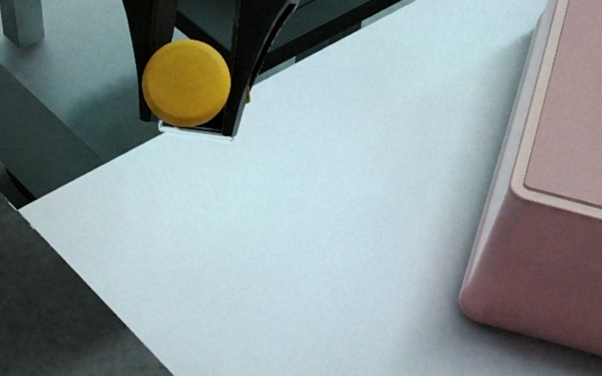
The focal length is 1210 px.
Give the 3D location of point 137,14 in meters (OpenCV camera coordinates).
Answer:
(-0.071, -0.075, 0.522)

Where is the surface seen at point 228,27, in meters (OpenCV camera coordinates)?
(-0.055, -0.121, 0.914)

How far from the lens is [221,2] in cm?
93.6

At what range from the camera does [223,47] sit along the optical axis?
0.900m

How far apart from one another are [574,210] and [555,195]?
0.013m

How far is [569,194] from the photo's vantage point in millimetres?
661

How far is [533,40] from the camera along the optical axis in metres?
0.905

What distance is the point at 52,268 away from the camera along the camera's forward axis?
1.987ft

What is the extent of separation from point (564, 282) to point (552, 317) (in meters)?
0.031

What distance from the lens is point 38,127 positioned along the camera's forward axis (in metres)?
1.536

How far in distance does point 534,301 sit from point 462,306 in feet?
0.149

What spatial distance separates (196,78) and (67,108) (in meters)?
1.024

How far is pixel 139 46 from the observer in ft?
1.724

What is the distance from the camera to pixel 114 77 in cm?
154.6

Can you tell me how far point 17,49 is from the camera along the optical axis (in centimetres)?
157.3

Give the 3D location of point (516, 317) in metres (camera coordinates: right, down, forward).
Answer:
(0.126, 0.076, 0.717)
